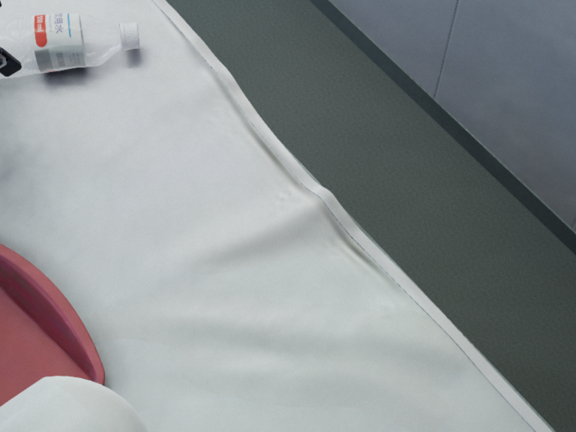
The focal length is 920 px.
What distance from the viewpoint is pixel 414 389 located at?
0.934m

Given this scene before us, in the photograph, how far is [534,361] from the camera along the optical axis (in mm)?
1736

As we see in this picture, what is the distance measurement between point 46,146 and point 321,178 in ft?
3.011

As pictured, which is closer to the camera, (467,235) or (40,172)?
(40,172)

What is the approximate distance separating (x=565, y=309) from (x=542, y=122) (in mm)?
381

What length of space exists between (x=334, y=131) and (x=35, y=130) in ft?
3.212

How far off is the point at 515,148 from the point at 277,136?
50.5 cm

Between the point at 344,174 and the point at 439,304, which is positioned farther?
the point at 344,174

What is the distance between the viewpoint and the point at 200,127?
3.556 feet

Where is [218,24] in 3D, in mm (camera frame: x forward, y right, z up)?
(2108, -159, 440)

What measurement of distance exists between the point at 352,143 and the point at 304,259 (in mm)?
985

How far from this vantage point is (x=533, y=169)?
5.882 ft

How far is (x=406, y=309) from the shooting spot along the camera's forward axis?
3.196 feet

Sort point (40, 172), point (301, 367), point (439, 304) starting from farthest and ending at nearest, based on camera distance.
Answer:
point (439, 304) → point (40, 172) → point (301, 367)

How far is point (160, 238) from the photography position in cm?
101.8

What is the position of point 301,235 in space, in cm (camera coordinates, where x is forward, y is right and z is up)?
(101.2, 1.5, -2.1)

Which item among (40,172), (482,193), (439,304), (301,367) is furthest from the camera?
(482,193)

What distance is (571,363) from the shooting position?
1.734 meters

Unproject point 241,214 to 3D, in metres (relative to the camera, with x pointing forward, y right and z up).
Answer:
(1.031, -0.053, 0.001)

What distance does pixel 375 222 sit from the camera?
187.3cm

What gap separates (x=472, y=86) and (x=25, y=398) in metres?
1.421

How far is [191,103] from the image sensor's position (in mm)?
1096

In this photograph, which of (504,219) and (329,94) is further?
(329,94)
